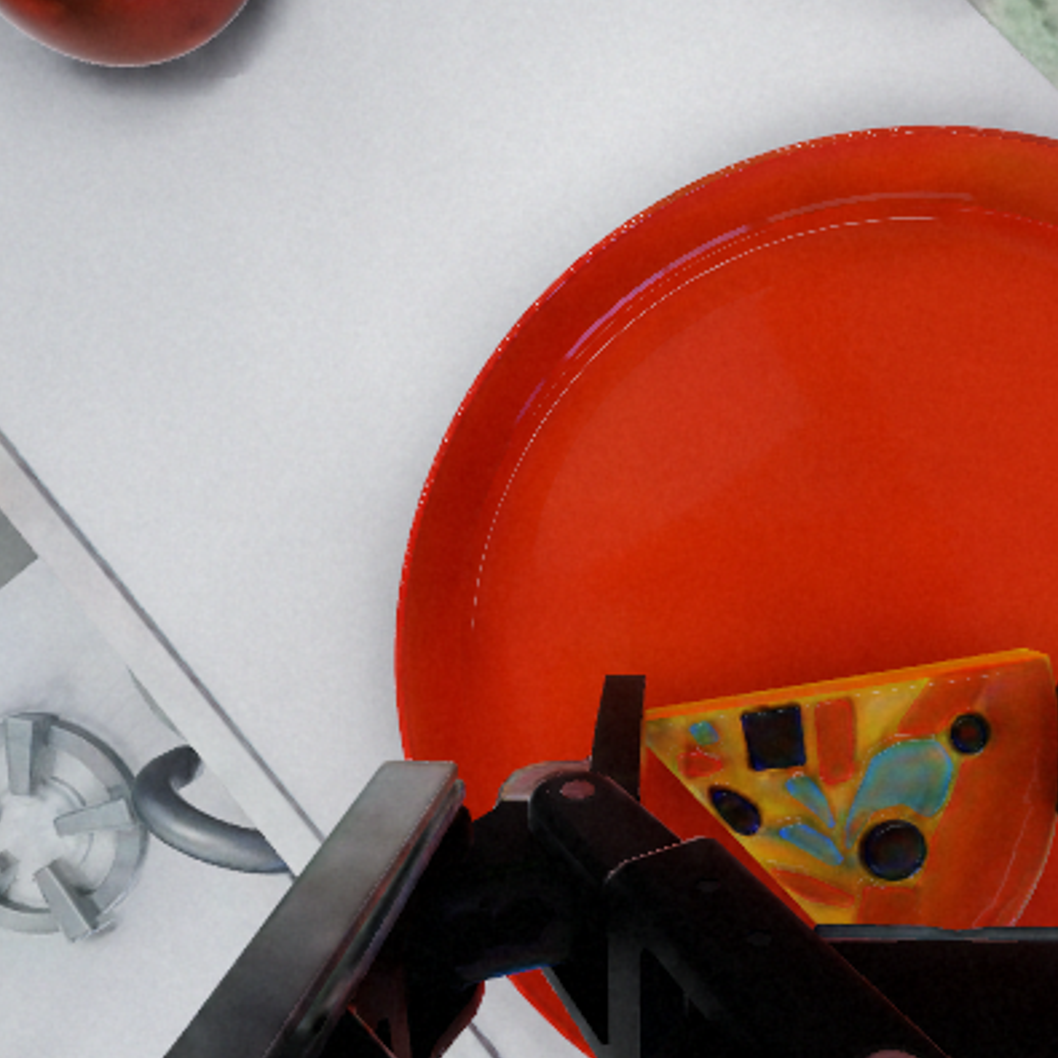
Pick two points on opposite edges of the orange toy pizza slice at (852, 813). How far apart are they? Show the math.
True span ≈ 5.4 cm
Edge pixels: (731, 833), (1057, 780)
Apparent span = √((1057 - 731)² + (833 - 780)²) = 330 px
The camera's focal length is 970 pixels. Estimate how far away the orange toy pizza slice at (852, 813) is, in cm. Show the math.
Distance = focal length · true span / apparent span = 970 · 5.4 / 330 = 15.9 cm
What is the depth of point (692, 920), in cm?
8.8
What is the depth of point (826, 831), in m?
0.16
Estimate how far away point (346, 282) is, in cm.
18.7
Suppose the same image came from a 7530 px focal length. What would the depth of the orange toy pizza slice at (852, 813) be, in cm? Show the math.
Distance = focal length · true span / apparent span = 7530 · 5.4 / 330 = 123.2 cm
